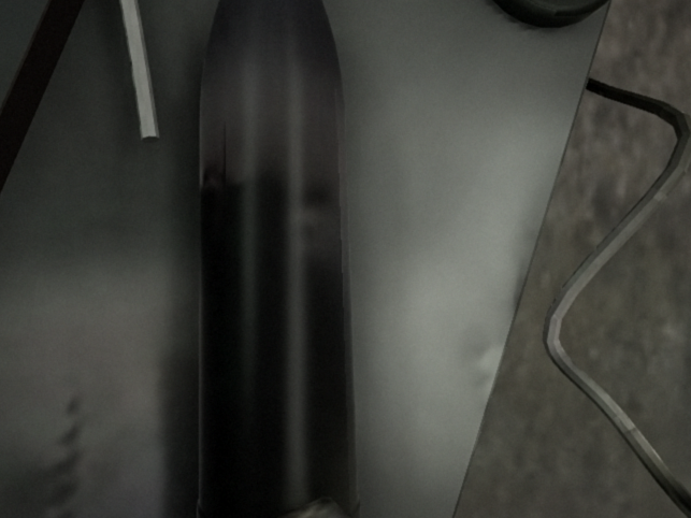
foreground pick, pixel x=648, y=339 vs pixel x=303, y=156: pixel x=303, y=156
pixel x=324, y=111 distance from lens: 5 in
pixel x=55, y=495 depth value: 5 in
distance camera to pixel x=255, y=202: 4 in
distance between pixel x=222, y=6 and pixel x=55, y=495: 5 in
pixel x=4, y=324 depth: 5 in
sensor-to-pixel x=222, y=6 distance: 5 in
